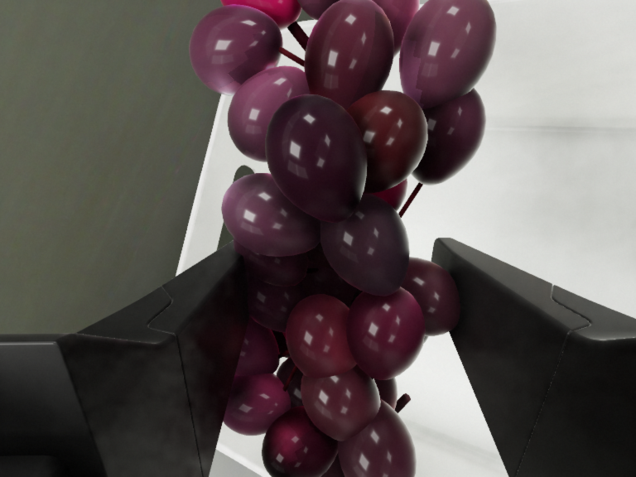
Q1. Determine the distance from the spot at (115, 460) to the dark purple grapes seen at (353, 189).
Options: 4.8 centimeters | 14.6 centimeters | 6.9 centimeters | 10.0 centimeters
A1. 4.8 centimeters

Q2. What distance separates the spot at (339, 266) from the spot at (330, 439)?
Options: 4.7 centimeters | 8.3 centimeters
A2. 4.7 centimeters

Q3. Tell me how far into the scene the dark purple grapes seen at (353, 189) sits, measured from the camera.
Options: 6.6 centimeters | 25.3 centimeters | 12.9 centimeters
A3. 6.6 centimeters

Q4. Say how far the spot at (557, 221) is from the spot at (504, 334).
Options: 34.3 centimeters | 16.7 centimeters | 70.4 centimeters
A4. 16.7 centimeters

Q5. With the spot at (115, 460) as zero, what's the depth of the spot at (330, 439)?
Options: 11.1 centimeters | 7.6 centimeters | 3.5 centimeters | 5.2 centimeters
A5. 5.2 centimeters

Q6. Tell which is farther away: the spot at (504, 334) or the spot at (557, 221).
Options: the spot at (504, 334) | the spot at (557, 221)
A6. the spot at (557, 221)

